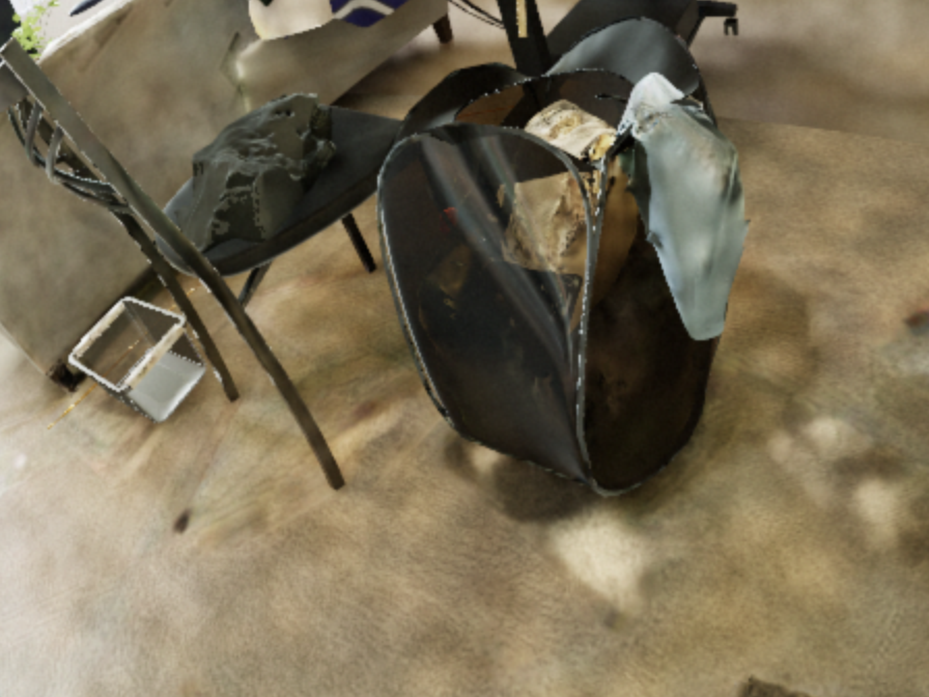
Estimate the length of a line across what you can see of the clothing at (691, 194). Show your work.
Actual size ~ 30.9 cm
Opposite edges: (655, 73), (725, 306)
Size in the image = sqrt((725 - 655)**2 + (306 - 73)**2) = 243 px
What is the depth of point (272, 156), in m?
1.006
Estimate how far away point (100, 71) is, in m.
1.423
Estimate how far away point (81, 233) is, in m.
1.512
